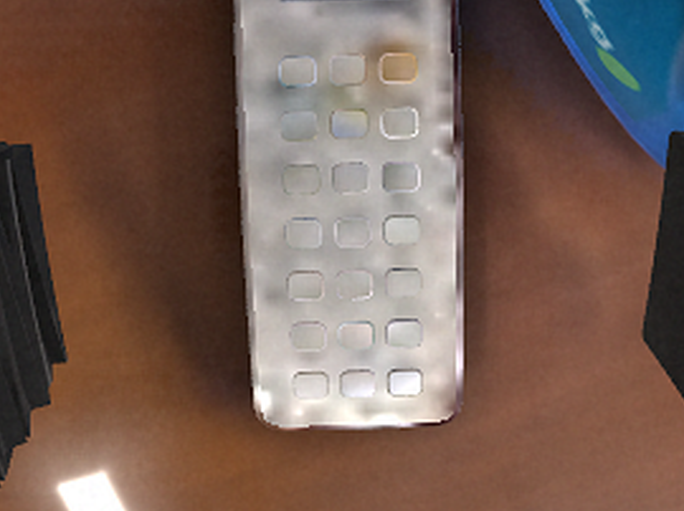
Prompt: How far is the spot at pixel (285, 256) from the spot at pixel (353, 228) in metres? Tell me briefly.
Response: Somewhere around 0.017 metres.

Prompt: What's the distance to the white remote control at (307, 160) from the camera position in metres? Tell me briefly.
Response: I'd estimate 0.160 metres.

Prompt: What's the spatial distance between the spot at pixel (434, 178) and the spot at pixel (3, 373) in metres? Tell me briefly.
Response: Roughly 0.111 metres in a straight line.

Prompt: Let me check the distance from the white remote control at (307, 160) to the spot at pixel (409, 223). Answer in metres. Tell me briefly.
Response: Straight line: 0.026 metres.

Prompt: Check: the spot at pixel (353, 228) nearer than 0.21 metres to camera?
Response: Yes

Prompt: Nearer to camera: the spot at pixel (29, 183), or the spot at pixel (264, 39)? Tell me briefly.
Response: Going with the spot at pixel (29, 183).

